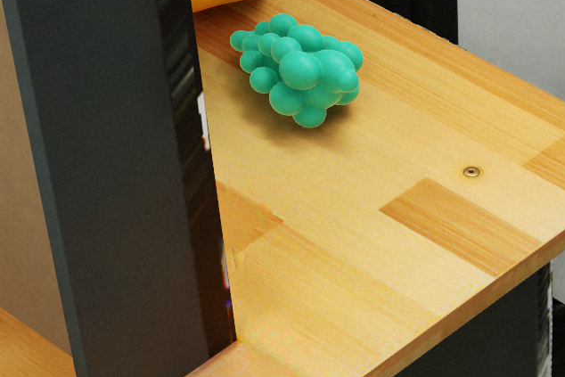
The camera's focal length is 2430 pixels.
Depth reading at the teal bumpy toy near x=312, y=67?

The camera is separated from the teal bumpy toy near x=312, y=67 by 1.022 m.

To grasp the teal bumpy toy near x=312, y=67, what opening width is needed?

To fit around the teal bumpy toy near x=312, y=67, the fingers should spread 0.040 m.

